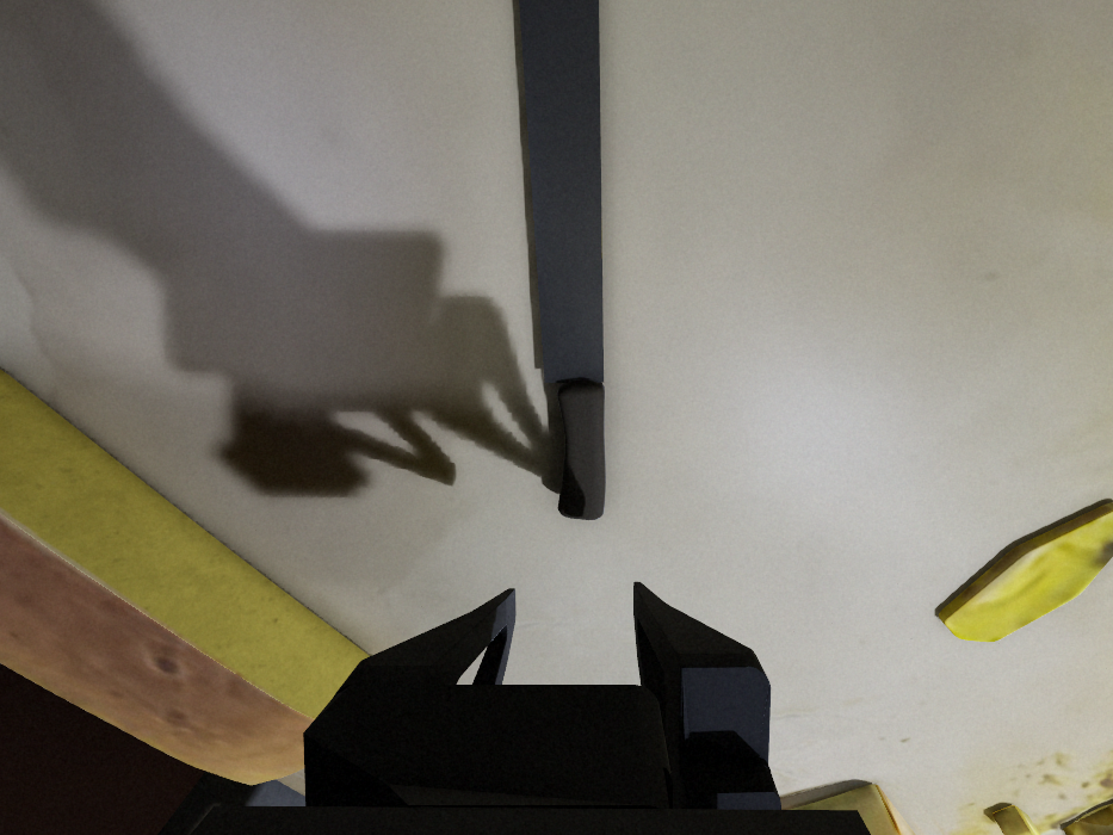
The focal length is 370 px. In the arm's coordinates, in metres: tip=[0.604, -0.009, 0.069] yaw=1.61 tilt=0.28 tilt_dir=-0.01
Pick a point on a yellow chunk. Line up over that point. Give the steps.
Yellow chunk: at (1033, 588)
Where the gripper would land: (581, 515)
Error right in the picture ≈ 0.255 m
Error up in the picture ≈ -0.041 m
Picture right, in the arm's axes = (cos(yaw), sin(yaw)) = (cos(1.61), sin(1.61)) = (-0.039, 0.999)
Picture up, in the arm's axes = (-sin(yaw), cos(yaw)) = (-0.999, -0.039)
Move = error right · picture right + error up · picture up = 0.255 · (-0.039, 0.999) + (-0.041) · (-0.999, -0.039) = (0.031, 0.256) m
Goal = tip + move = (0.604, -0.009) + (0.031, 0.256) = (0.635, 0.247) m
Distance to move = √(0.031² + 0.256²) = 0.258 m
Lined up already (within 0.02 m)? 0.258 ≥ 0.02, so no
